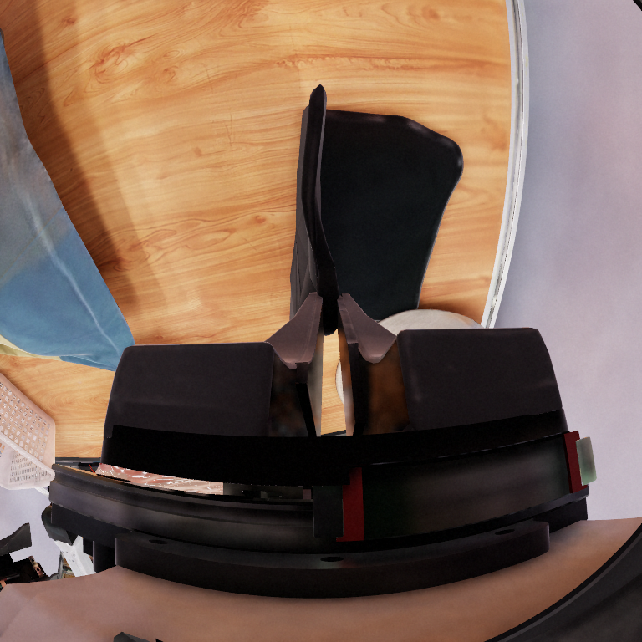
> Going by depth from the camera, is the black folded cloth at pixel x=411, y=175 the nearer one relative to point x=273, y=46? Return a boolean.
false
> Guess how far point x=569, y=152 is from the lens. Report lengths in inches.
about 9.0 in
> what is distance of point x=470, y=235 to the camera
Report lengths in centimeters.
about 31.3 cm
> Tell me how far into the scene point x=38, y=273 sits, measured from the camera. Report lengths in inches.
about 6.7 in
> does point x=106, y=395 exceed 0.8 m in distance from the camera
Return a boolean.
false
